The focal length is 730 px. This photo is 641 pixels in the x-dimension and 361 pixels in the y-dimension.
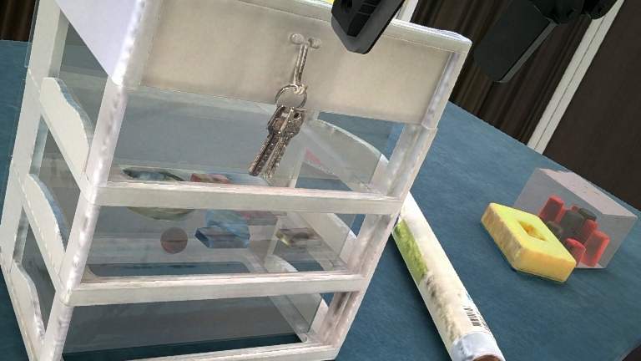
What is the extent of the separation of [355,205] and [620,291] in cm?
53.6

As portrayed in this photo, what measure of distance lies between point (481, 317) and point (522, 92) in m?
1.175

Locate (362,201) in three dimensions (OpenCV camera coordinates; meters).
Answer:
(0.027, 0.013, 0.462)

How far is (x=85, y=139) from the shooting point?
1.195 ft

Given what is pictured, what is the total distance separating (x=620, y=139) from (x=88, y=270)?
1.509m

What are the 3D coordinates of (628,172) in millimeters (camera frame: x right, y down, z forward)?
(703, -18, 1669)

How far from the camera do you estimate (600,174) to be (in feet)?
5.576

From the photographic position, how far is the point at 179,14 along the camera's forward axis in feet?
1.113

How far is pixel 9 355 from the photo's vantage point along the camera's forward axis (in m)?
0.419

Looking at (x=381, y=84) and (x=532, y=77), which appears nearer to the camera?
(x=381, y=84)

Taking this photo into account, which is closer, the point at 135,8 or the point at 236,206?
the point at 135,8

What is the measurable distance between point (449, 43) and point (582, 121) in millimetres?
1374

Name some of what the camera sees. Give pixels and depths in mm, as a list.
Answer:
- yellow block (535,254): 787 mm
- long white cylinder (471,333): 569 mm
- silver keys (276,131): 396 mm

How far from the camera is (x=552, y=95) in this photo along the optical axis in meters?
1.709

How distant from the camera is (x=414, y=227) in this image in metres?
0.713

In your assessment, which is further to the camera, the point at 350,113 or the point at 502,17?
the point at 350,113

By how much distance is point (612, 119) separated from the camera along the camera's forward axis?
65.61 inches

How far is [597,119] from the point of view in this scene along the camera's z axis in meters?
1.683
